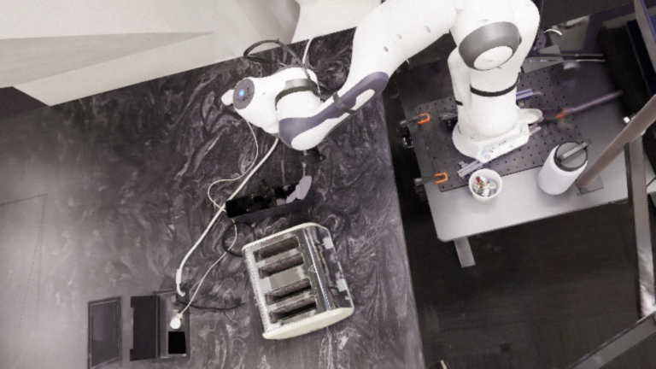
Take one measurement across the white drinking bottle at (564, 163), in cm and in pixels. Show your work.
Physical span: about 8.8 cm
Edges: (549, 155), (580, 173)
Span in pixels = sqrt((580 - 549)^2 + (173 - 155)^2) = 36 px
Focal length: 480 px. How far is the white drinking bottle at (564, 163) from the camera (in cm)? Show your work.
Depth = focal length * physical span / span in pixels = 480 * 8.8 / 36 = 117.3 cm
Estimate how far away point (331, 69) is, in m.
1.628
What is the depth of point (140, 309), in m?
1.527
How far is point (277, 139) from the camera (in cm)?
160.3
